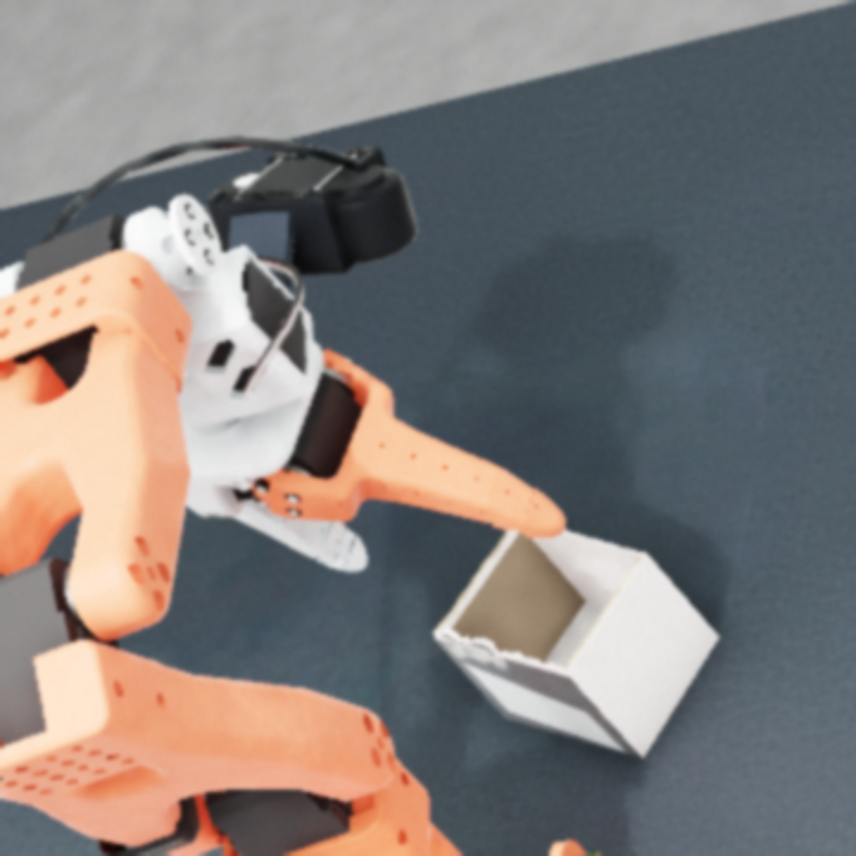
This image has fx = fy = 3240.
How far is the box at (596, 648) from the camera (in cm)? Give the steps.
Real span ≈ 7.8 cm
Edges: (478, 573), (679, 701)
Span in the image = √((679 − 478)² + (701 − 573)²) = 238 px
Depth = focal length × real span ÷ span in the image = 3240 × 7.8 ÷ 238 = 106.2 cm
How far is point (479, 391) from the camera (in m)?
1.189
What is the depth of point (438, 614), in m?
1.124
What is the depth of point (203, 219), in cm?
91.5
